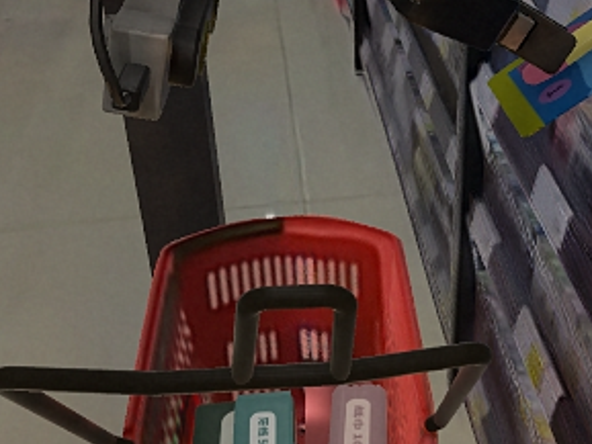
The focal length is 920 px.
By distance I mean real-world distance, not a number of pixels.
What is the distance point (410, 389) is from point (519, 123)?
64.3 cm

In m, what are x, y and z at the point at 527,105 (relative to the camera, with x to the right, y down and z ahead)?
(0.111, -0.056, 0.433)

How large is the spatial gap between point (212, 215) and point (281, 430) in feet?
1.291

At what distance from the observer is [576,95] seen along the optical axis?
40.9cm

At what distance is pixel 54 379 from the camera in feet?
2.178

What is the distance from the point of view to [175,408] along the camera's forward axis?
1.126 metres

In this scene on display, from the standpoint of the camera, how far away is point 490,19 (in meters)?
0.384

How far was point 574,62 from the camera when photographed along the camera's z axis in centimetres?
43.4

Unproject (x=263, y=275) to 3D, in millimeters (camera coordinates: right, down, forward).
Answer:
(-44, 73, 1290)

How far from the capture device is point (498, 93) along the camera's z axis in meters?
0.463

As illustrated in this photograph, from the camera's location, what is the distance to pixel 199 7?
0.401 meters

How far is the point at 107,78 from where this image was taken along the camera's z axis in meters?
0.313

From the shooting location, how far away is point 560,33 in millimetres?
419

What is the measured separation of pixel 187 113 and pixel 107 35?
3.118 ft

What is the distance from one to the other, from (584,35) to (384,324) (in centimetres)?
87.4

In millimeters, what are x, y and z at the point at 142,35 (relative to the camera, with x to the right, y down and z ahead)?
(-57, -69, 346)
